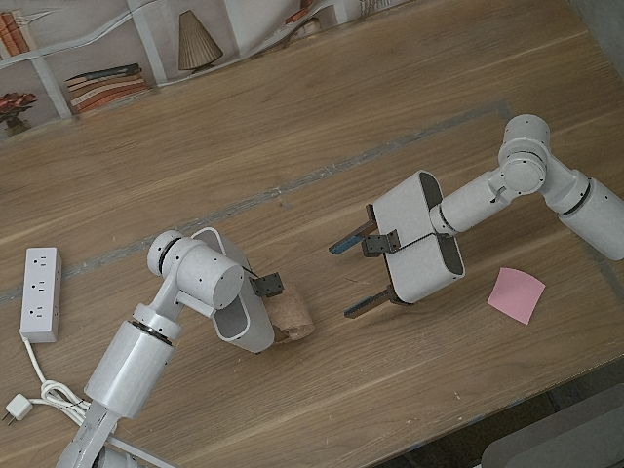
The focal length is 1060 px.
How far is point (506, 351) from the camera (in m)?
1.631
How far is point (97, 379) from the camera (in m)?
1.211
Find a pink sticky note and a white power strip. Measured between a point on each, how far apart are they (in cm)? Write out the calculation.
Pink sticky note: at (524, 288), depth ≈ 167.5 cm
White power strip: at (39, 326), depth ≈ 158.1 cm
Difference across the image ≈ 74.5 cm
Depth difference = 167.5 - 158.1 = 9.4 cm
Total distance = √(difference across the image² + depth difference²) = √(74.5² + 9.4²) = 75.1 cm
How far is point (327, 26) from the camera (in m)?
1.913
